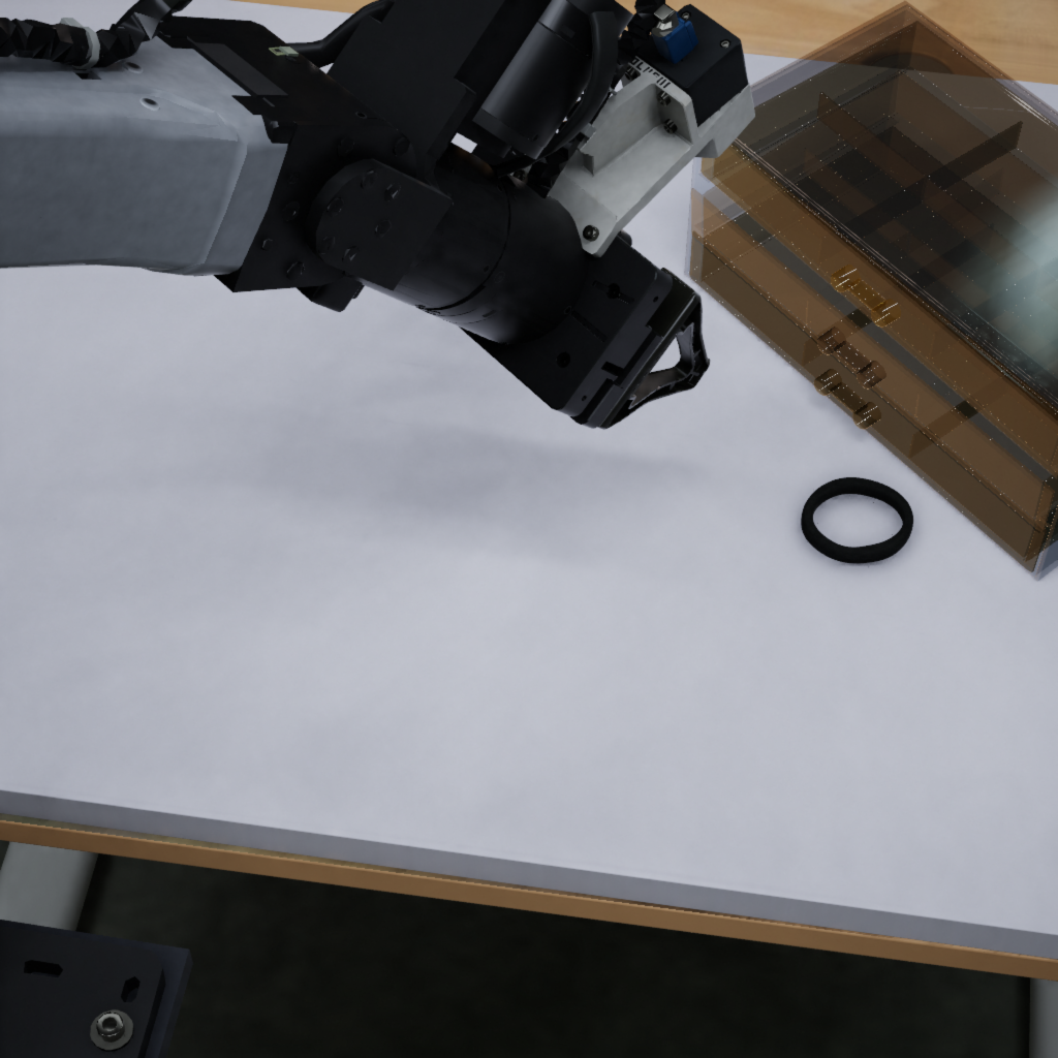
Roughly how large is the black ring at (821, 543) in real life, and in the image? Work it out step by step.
Real span ≈ 4.9 cm
Opposite edges: (800, 520), (913, 520)
Span in pixels = 913 - 800 = 113 px
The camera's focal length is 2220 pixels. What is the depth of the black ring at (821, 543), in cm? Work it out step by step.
Depth = focal length × real span / span in pixels = 2220 × 4.9 / 113 = 96.3 cm
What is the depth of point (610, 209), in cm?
80.7
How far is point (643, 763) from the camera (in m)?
0.918
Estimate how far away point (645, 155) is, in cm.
81.8
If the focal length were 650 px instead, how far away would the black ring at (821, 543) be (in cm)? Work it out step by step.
Depth = focal length × real span / span in pixels = 650 × 4.9 / 113 = 28.2 cm
